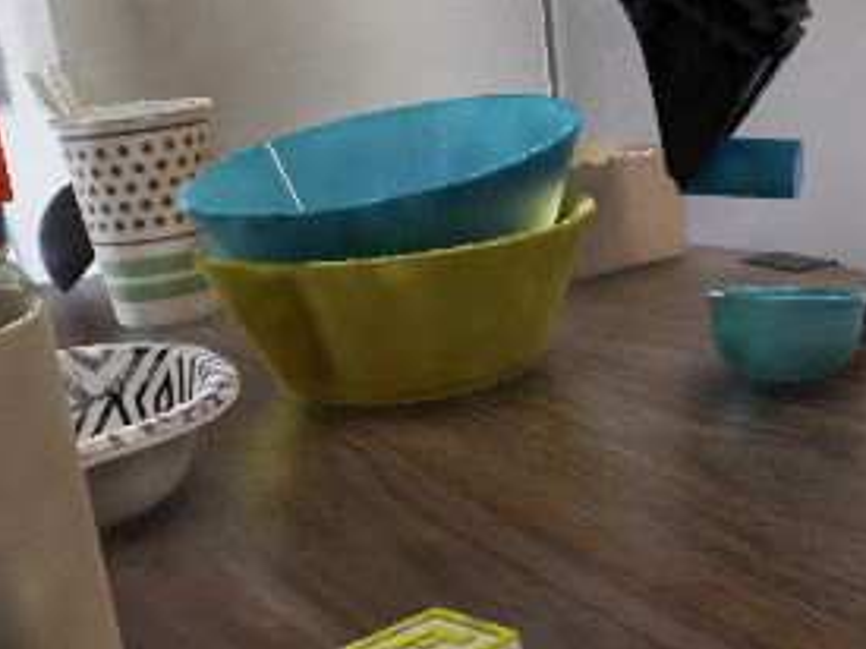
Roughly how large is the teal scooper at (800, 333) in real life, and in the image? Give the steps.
True span ≈ 5.6 cm
Edge pixels: (711, 333), (859, 333)
Apparent span = 859 - 711 = 148 px
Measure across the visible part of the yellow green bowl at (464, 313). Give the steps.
True span ≈ 13.6 cm
Edge pixels: (239, 328), (566, 286)
Apparent span = √((566 - 239)² + (328 - 286)²) = 330 px
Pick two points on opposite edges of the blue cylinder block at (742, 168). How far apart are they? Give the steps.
True span ≈ 5.1 cm
Edge pixels: (699, 168), (803, 168)
Apparent span = 803 - 699 = 104 px
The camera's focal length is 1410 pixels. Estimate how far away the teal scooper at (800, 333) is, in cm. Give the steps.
Depth = focal length × true span / apparent span = 1410 × 5.6 / 148 = 53.4 cm
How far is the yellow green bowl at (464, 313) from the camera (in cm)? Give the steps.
Depth = focal length × true span / apparent span = 1410 × 13.6 / 330 = 58.1 cm
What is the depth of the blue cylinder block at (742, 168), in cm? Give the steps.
Depth = focal length × true span / apparent span = 1410 × 5.1 / 104 = 69.1 cm
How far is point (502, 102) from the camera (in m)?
0.660
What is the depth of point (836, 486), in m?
0.449
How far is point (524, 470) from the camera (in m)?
0.494
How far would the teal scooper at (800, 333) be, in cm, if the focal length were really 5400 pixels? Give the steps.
Depth = focal length × true span / apparent span = 5400 × 5.6 / 148 = 204.3 cm
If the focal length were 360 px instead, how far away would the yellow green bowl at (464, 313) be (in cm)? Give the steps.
Depth = focal length × true span / apparent span = 360 × 13.6 / 330 = 14.8 cm
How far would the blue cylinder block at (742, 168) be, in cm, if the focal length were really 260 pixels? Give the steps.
Depth = focal length × true span / apparent span = 260 × 5.1 / 104 = 12.8 cm
